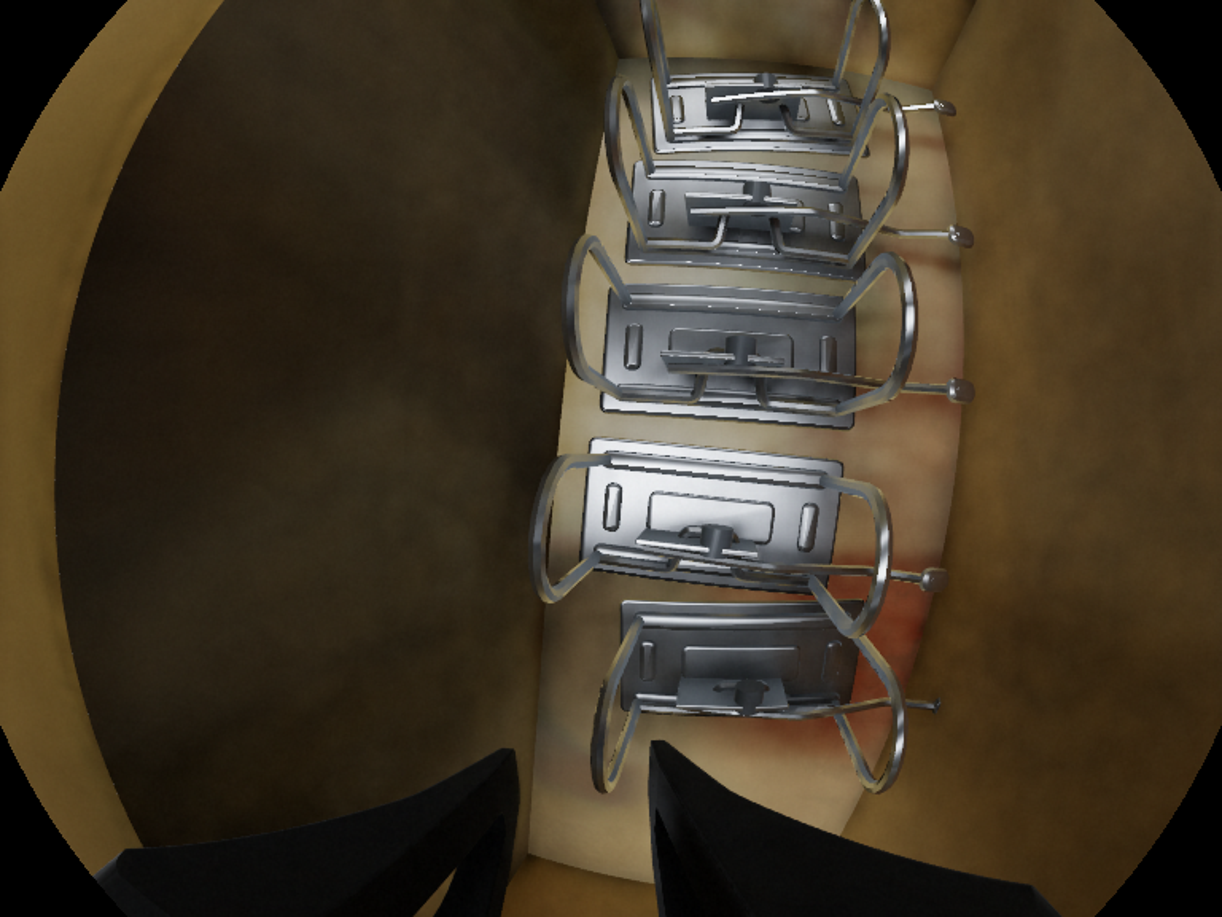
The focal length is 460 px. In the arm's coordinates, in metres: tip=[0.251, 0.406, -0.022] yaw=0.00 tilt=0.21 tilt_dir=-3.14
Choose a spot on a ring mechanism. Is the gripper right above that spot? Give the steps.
Ring mechanism: pixel (654, 642)
Spot straight below the gripper: (593, 746)
Error right in the picture ~ 0.006 m
Error up in the picture ~ 0.002 m
Picture right, in the arm's axes = (cos(yaw), sin(yaw)) = (cos(0.00), sin(0.00)) = (1.000, 0.000)
Picture up, in the arm's axes = (-sin(yaw), cos(yaw)) = (0.000, 1.000)
Move = error right * picture right + error up * picture up = 0.006 * (1.000, 0.000) + 0.002 * (0.000, 1.000) = (0.006, 0.002) m
Goal = tip + move = (0.251, 0.406) + (0.006, 0.002) = (0.257, 0.408) m
Length of the move = sqrt(0.006**2 + 0.002**2) = 0.006 m
Lined up (within 0.02 m)? 0.006 < 0.02, so yes
